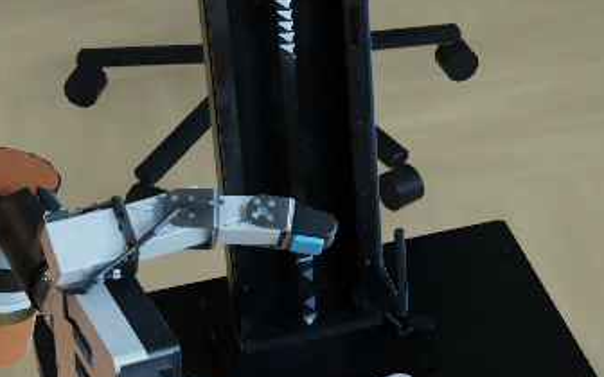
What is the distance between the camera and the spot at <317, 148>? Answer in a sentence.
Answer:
That's 1.94m.
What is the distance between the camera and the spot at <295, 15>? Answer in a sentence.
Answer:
That's 1.85m.
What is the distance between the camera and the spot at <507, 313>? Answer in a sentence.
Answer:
That's 2.09m.
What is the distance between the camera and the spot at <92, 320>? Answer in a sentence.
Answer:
That's 1.13m.
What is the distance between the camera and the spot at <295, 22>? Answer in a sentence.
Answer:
That's 1.86m.
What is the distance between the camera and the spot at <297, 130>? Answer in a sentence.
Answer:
That's 1.88m.
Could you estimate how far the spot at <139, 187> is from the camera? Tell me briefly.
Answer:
2.89m.
